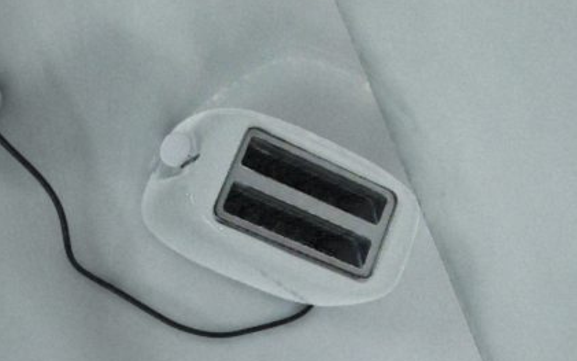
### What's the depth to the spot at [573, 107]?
62.5 centimeters.

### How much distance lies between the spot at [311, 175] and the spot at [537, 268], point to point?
23.6 centimeters.

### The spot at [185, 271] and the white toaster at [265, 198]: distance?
15.9 centimeters.

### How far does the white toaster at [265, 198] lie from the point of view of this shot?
71.6 centimeters.

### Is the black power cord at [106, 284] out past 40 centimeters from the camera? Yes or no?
Yes.

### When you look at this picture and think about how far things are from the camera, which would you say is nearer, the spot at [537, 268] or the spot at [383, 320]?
The spot at [537, 268].

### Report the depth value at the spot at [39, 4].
81.1 centimeters.

